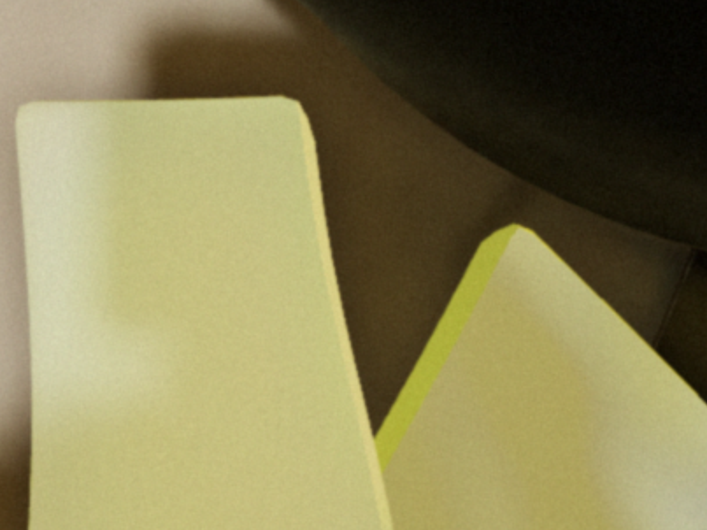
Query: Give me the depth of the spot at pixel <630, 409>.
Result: 112mm.
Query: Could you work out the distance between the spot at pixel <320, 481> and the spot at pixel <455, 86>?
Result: 30mm.
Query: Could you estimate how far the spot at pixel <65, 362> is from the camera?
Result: 96mm.
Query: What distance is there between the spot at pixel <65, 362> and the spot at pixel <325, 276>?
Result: 21mm.
